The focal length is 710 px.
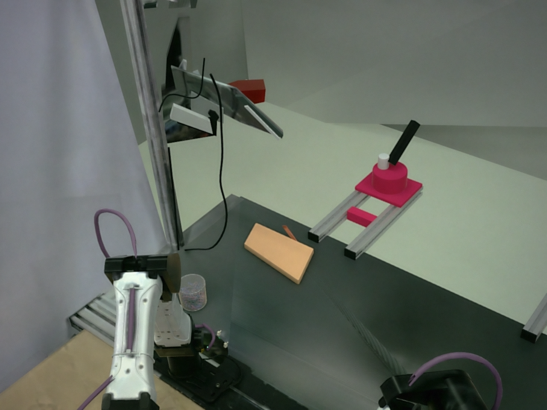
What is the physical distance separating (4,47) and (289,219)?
2.678ft

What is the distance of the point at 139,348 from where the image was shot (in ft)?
3.14

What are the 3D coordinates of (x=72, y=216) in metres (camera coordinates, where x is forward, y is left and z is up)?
(1.436, 0.410, -0.024)

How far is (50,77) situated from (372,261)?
0.81 metres

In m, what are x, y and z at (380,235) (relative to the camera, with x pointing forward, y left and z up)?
(1.695, -0.256, -0.074)

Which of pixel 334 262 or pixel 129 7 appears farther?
pixel 334 262

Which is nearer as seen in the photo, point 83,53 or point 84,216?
point 83,53

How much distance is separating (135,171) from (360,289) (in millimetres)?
557

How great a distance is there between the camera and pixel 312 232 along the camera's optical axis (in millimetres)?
1679

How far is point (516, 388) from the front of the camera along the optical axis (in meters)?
1.33

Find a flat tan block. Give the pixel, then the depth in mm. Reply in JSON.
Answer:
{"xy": [266, 243], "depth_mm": 1668}

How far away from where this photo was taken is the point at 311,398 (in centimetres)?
133.3

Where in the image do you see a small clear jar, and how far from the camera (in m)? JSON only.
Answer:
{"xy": [194, 302], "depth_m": 1.507}

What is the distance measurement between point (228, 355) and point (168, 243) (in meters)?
0.37

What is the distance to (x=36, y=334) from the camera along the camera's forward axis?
1.48 meters

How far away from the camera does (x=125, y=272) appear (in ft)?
3.31

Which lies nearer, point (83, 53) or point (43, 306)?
point (83, 53)

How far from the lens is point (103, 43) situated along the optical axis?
52.65 inches

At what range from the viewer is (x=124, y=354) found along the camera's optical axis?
0.95 meters
